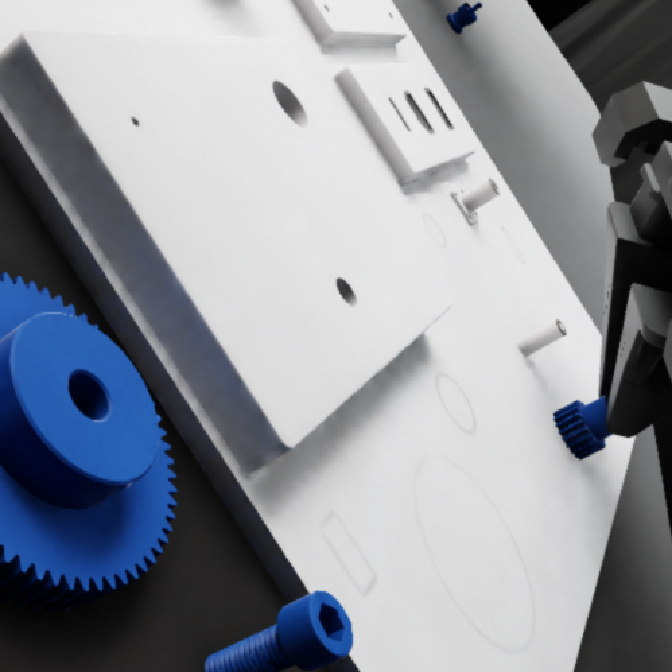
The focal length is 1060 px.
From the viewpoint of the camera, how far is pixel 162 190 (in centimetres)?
23.8

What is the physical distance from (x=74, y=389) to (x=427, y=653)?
0.12 m

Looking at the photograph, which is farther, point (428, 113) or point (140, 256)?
point (428, 113)

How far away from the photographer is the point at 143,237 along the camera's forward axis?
22.5cm

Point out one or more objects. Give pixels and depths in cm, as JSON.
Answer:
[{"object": "large blue gear", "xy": [46, 431], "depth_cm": 16.6}, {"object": "small blue gear", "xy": [574, 428], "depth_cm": 43.1}]

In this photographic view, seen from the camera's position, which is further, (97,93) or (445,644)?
(445,644)

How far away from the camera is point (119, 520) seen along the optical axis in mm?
186

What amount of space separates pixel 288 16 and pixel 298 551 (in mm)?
254

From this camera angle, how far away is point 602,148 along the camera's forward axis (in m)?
0.44

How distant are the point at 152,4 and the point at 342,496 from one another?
0.16 m

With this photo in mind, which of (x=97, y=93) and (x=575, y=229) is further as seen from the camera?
(x=575, y=229)

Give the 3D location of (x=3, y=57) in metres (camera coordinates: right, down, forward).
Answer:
(-0.071, -0.059, 0.226)

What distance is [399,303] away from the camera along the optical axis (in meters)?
0.32

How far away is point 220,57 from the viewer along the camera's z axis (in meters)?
0.30

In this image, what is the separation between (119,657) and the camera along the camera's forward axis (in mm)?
183

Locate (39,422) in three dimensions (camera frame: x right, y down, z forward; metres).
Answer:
(-0.047, 0.014, 0.166)

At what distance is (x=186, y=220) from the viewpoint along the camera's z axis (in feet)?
0.79

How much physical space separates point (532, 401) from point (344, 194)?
0.459ft
